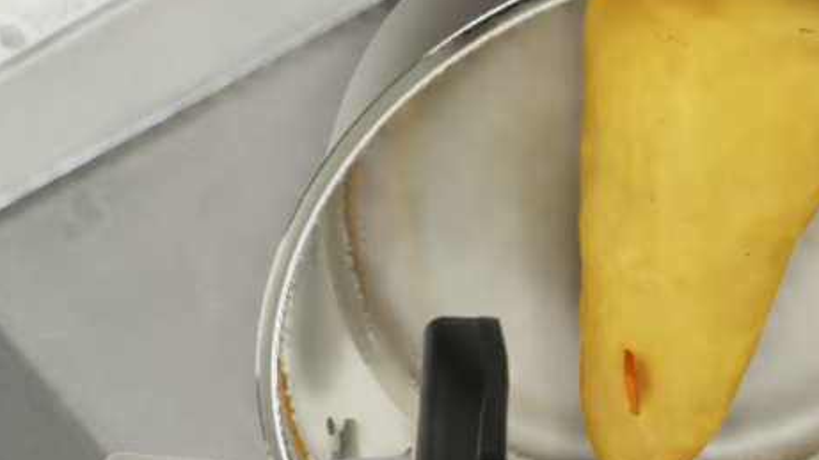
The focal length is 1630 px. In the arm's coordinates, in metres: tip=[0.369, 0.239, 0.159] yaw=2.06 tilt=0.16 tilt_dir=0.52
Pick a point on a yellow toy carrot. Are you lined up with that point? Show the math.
Yellow toy carrot: at (693, 226)
Going straight down, the gripper lands at: (697, 119)
Gap right in the picture: about 0.002 m
Gap up in the picture: about -0.018 m
Picture right, in the arm's axes = (cos(yaw), sin(yaw)) = (cos(2.06), sin(2.06)) = (-0.470, 0.883)
Picture up, in the arm's axes = (-sin(yaw), cos(yaw)) = (-0.883, -0.470)
Move = gap right * picture right + gap up * picture up = 0.002 * (-0.470, 0.883) + (-0.018) * (-0.883, -0.470) = (0.015, 0.010) m
New position = tip + move = (0.369, 0.239) + (0.015, 0.010) = (0.384, 0.249) m
Distance to move = sqrt(0.015^2 + 0.010^2) = 0.018 m
Lined up (within 0.02 m)? 0.018 < 0.02, so yes
